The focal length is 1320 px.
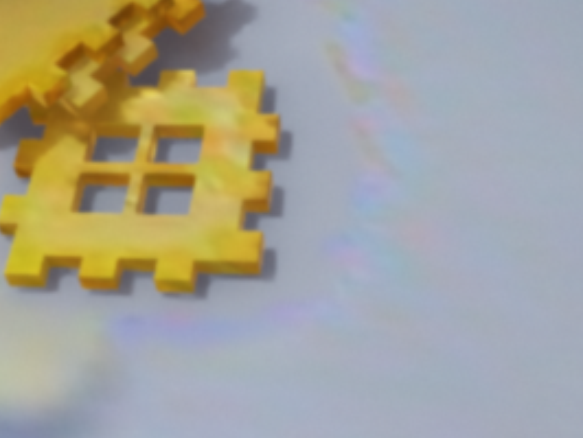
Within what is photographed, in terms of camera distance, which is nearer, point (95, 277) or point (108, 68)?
point (95, 277)

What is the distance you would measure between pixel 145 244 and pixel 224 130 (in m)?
0.029

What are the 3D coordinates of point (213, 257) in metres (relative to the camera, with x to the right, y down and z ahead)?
(-0.014, 0.007, 0.234)

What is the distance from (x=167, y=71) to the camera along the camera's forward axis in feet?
0.864

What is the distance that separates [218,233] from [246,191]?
0.010 meters

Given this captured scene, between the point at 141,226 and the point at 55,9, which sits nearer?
the point at 141,226

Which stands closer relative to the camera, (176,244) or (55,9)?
(176,244)

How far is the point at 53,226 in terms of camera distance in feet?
0.795

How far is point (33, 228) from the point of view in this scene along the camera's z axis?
9.54 inches

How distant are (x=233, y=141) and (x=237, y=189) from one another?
12mm

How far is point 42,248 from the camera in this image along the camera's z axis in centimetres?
23.9

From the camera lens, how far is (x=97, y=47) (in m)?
0.253

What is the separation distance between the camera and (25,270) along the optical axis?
23.7cm

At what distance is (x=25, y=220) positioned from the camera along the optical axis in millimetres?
244

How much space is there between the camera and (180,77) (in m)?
0.262

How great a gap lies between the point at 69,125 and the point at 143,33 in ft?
0.078

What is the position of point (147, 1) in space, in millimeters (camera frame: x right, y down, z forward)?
(-28, -43, 259)
